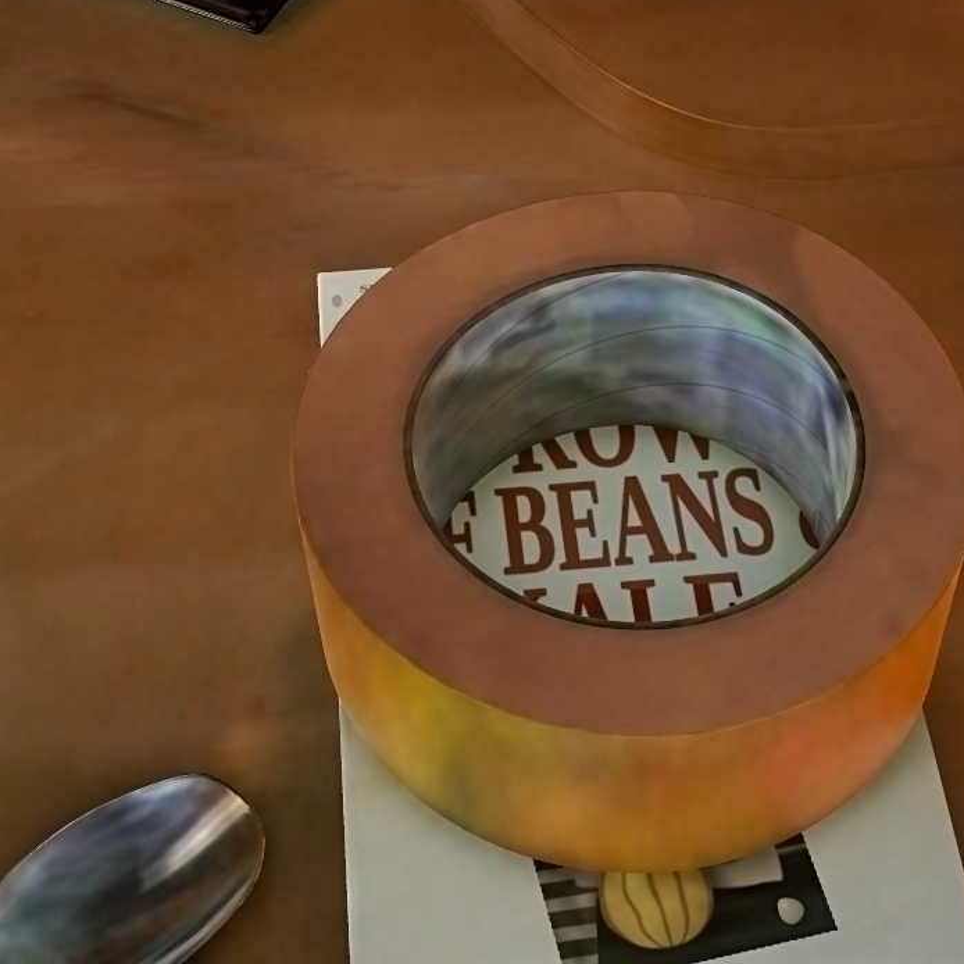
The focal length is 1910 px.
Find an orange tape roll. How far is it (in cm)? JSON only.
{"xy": [600, 764], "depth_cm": 29.9}
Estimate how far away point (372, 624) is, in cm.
30.3
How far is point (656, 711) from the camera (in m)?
0.29
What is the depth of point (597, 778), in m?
0.30
